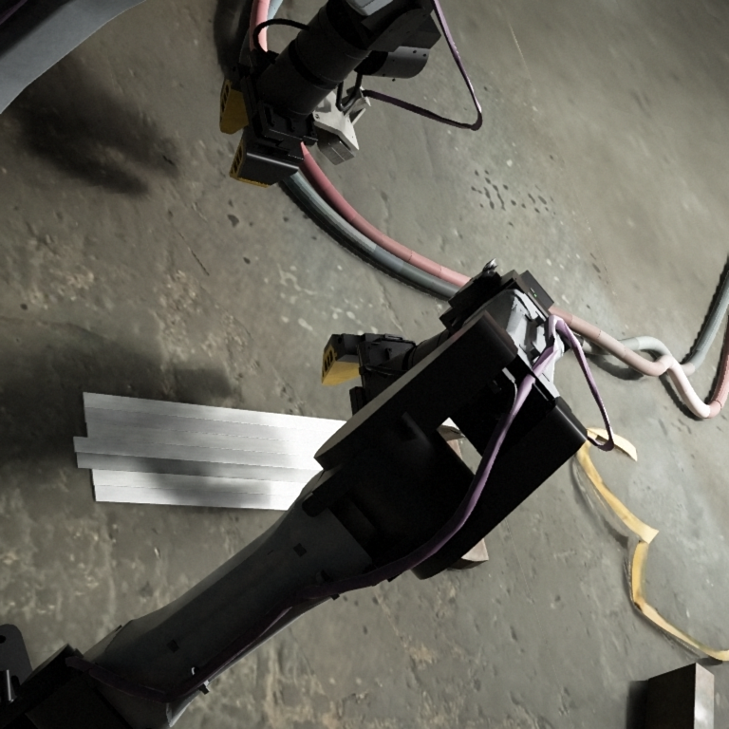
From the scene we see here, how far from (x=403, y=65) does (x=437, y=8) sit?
0.116 meters

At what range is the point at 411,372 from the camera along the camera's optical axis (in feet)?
2.015

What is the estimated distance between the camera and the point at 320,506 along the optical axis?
0.596 metres

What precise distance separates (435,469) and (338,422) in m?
0.525

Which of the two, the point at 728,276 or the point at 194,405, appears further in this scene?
the point at 728,276

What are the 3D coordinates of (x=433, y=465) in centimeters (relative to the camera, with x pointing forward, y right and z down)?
(58.9, 3.7, 5.4)

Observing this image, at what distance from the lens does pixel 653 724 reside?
1178 mm

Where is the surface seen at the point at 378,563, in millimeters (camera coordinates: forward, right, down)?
(597, 7, 108)

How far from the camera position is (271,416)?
3.472ft

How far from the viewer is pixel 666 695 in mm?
1188

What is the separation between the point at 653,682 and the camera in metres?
1.216

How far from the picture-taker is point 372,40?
928 mm

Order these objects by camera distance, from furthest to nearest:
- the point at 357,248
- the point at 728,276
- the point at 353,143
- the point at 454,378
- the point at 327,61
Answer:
the point at 728,276 > the point at 357,248 > the point at 353,143 > the point at 327,61 > the point at 454,378

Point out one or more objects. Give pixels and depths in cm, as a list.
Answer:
- straight strip (208,428): 100.4 cm
- flat strip (211,467): 98.6 cm

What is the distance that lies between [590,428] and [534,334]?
686mm

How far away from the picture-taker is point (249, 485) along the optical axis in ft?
3.291

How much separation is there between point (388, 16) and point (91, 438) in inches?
16.99

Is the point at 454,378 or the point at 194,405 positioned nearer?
the point at 454,378
